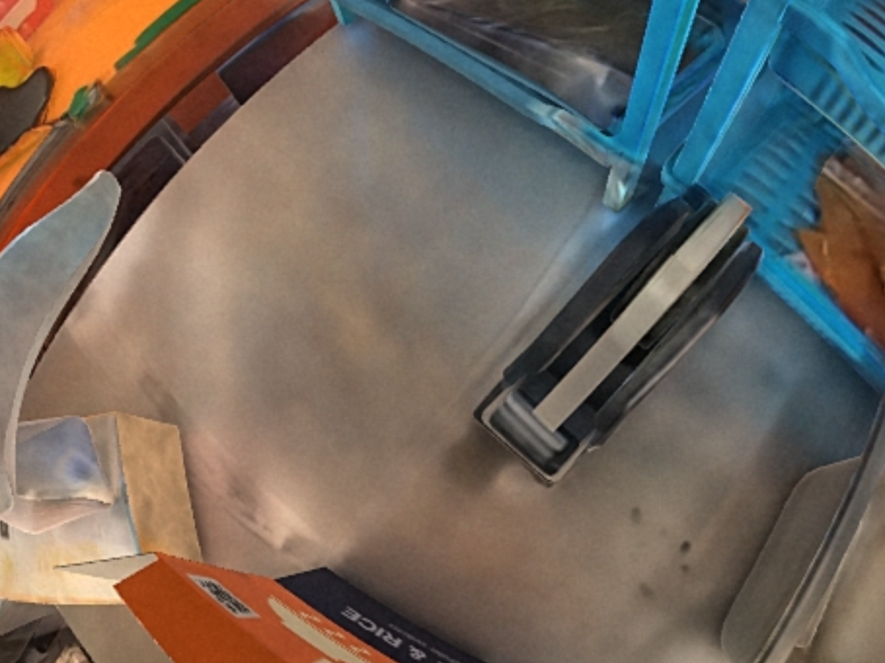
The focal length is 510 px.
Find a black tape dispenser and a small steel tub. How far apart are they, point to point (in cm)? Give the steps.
Black tape dispenser: pixel (577, 400), depth ≈ 20.1 cm
Small steel tub: pixel (831, 656), depth ≈ 21.3 cm
Difference in the image plane ≈ 22.3 cm
Depth difference = 21.3 − 20.1 = 1.2 cm
Straight-line distance = √(difference in the image plane² + depth difference²) = √(22.3² + 1.2²) = 22.3 cm
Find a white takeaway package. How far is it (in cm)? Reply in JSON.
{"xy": [114, 484], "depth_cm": 20.5}
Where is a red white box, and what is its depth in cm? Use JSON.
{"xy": [41, 18], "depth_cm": 40.3}
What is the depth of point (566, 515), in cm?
26.7
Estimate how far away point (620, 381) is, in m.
0.247
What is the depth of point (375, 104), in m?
0.333
